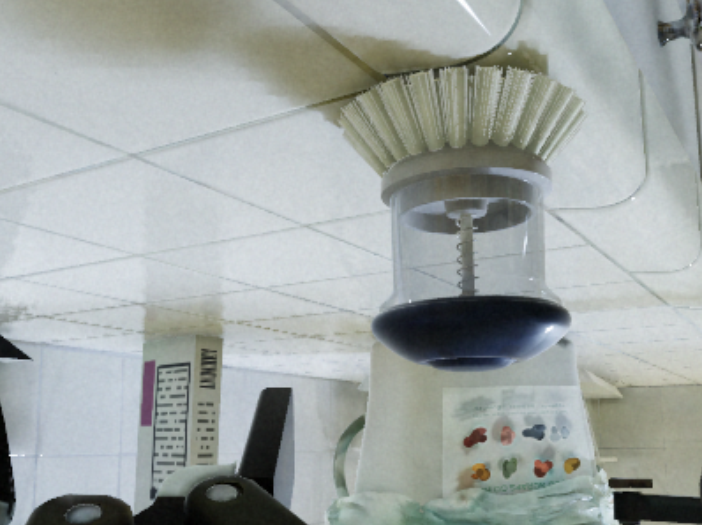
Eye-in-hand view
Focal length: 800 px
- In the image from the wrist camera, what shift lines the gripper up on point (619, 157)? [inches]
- right 2.8 inches / up 1.4 inches
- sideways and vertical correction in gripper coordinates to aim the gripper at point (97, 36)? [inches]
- left 3.7 inches / up 3.0 inches
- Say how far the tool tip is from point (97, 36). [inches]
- 5.3 inches
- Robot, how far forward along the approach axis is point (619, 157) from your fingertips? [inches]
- 6.1 inches
